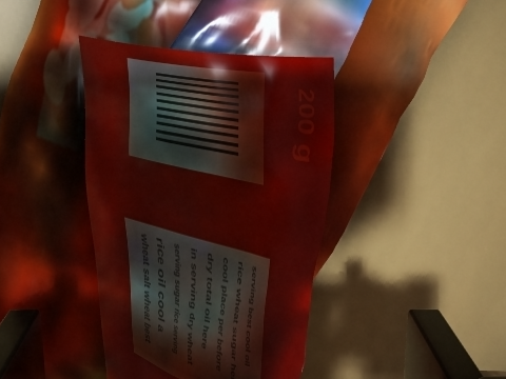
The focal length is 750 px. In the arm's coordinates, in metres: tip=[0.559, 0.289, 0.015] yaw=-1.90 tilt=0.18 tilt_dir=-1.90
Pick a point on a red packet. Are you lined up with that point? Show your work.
Red packet: at (210, 226)
Going straight down, the gripper lands at: (210, 296)
Error right in the picture ≈ 0.000 m
Error up in the picture ≈ 0.021 m
Picture right, in the arm's axes = (cos(yaw), sin(yaw)) = (cos(-1.90), sin(-1.90)) = (-0.323, -0.946)
Picture up, in the arm's axes = (-sin(yaw), cos(yaw)) = (0.946, -0.323)
Move = error right × picture right + error up × picture up = 0.000 × (-0.323, -0.946) + 0.021 × (0.946, -0.323) = (0.020, -0.007) m
Goal = tip + move = (0.559, 0.289) + (0.020, -0.007) = (0.579, 0.282) m
Distance to move = √(0.020² + (-0.007)²) = 0.021 m
Lined up (within 0.02 m)? 0.021 ≥ 0.02, so no
